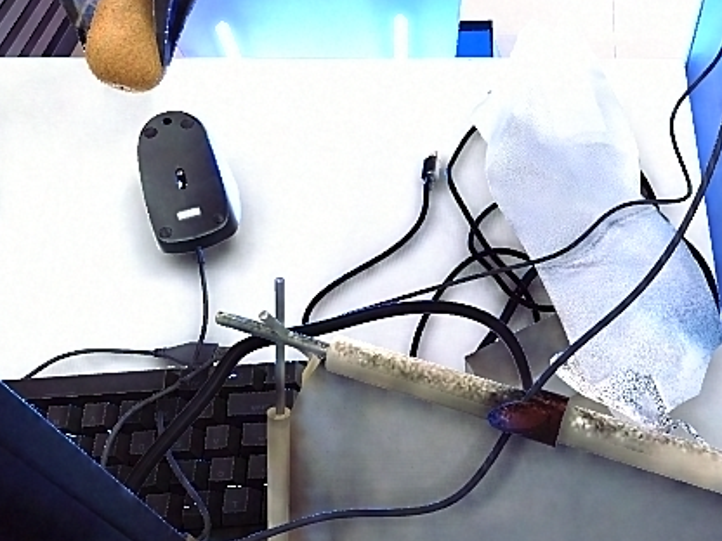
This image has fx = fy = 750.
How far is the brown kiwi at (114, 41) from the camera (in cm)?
49.3
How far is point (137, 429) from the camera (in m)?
0.40
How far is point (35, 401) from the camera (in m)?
0.41
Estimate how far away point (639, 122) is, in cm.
55.4
